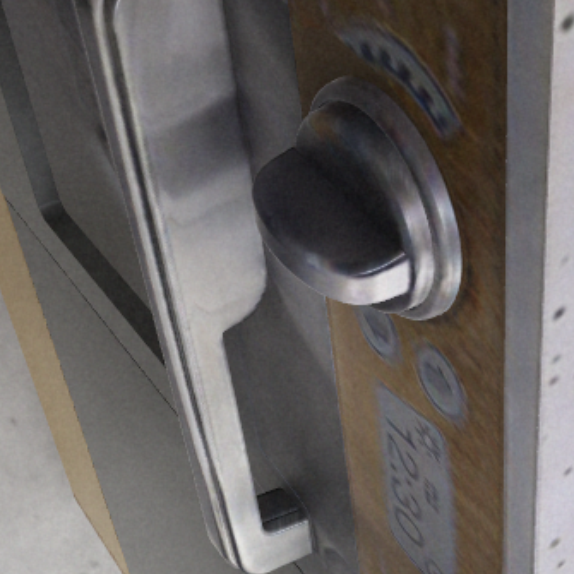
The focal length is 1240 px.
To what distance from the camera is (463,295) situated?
26.4 cm

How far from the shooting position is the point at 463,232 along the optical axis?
0.832 feet

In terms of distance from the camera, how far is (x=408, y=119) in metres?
0.254

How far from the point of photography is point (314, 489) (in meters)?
0.412

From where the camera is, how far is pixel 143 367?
0.570m

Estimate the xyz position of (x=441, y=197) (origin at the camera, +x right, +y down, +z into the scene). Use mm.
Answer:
(30, -17, 251)

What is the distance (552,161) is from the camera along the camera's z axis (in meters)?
0.213

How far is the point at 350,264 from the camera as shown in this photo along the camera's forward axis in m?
0.256

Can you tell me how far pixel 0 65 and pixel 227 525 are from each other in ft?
0.903

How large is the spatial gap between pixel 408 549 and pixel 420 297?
0.114m

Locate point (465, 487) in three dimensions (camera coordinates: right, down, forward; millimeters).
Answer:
(43, 49, 303)

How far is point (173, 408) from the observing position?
549mm

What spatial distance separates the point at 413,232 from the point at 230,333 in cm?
17.7

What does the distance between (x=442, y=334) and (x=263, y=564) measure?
7.04 inches

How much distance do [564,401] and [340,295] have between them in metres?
0.049

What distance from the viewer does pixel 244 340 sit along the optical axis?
41.3 cm

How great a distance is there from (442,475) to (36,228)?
1.301 feet

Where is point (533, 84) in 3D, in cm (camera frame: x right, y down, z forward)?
(3.9, -3.2, 20.8)
